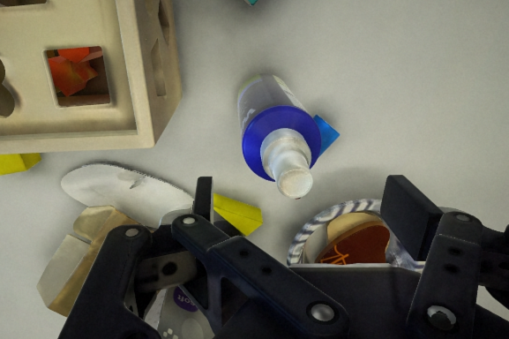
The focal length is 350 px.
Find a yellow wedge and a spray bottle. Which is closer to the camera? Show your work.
Yellow wedge: pixel (239, 219), depth: about 36.6 cm
Spray bottle: pixel (282, 108), depth: about 20.8 cm
Depths: 20.8 < 36.6
Closer: spray bottle
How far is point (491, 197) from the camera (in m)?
0.388
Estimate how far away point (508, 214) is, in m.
0.397
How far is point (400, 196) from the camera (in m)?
0.148
